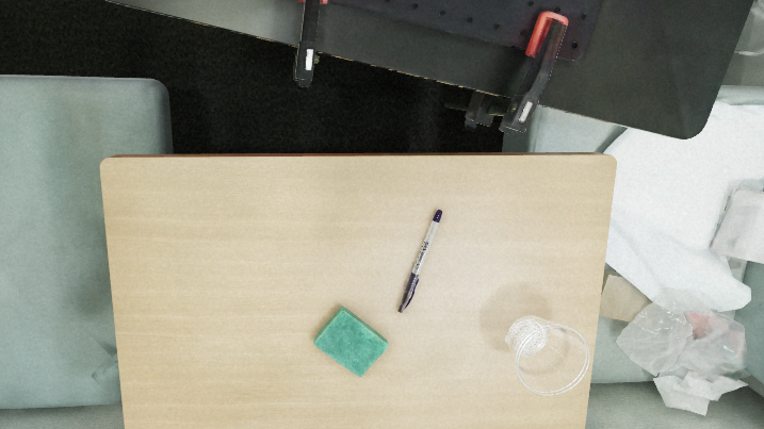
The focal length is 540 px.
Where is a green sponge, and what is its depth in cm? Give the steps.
Position in the image: (358, 351)
Opposite edges: (326, 323), (375, 360)
Size in the image = sqrt((375 - 326)^2 + (360 - 323)^2) = 61 px
Physical size ≈ 8.3 cm
Depth = focal length * physical size / size in the image = 540 * 8.3 / 61 = 73.5 cm
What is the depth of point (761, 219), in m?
0.970
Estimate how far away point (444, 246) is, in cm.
70.5
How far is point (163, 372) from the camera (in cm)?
70.8
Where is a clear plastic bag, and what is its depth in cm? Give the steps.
Position in the image: (665, 335)
Opposite edges: (655, 375), (728, 317)
Size in the image = sqrt((728 - 655)^2 + (375 - 317)^2) = 93 px
Physical size ≈ 18.0 cm
Depth = focal length * physical size / size in the image = 540 * 18.0 / 93 = 104.5 cm
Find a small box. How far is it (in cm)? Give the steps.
Position in the image: (757, 237)
Opposite edges: (739, 258), (759, 190)
Size in the image = sqrt((759 - 739)^2 + (258 - 190)^2) = 71 px
Physical size ≈ 13.0 cm
Depth = focal length * physical size / size in the image = 540 * 13.0 / 71 = 98.9 cm
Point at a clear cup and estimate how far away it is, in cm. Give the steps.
Position in the image: (561, 351)
Opposite edges: (525, 388), (580, 333)
Size in the image = sqrt((580 - 525)^2 + (388 - 333)^2) = 78 px
Physical size ≈ 9.5 cm
Depth = focal length * physical size / size in the image = 540 * 9.5 / 78 = 65.8 cm
